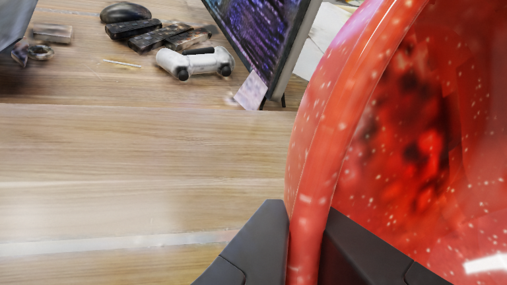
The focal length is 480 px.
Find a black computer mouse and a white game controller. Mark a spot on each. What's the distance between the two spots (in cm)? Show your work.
Black computer mouse: pixel (117, 16), depth ~ 107.7 cm
White game controller: pixel (188, 59), depth ~ 93.6 cm
Offset in the image plane ~ 21.6 cm
Depth offset = 107.7 - 93.6 = 14.1 cm
Total distance = sqrt(offset in the image plane**2 + depth offset**2) = sqrt(21.6**2 + 14.1**2) = 25.8 cm
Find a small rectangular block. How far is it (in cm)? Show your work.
Location: (43, 28)
Edge pixels: (33, 30), (71, 34)
Size in the image = sqrt((71 - 33)**2 + (34 - 30)**2) = 38 px
True size ~ 7.6 cm
Distance from the camera = focal length * true size / size in the image = 480 * 7.6 / 38 = 96.0 cm
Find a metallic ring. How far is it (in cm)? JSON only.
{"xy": [39, 48], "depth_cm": 93.4}
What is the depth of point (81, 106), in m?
0.71
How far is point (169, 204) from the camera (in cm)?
58.5
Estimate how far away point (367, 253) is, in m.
0.08
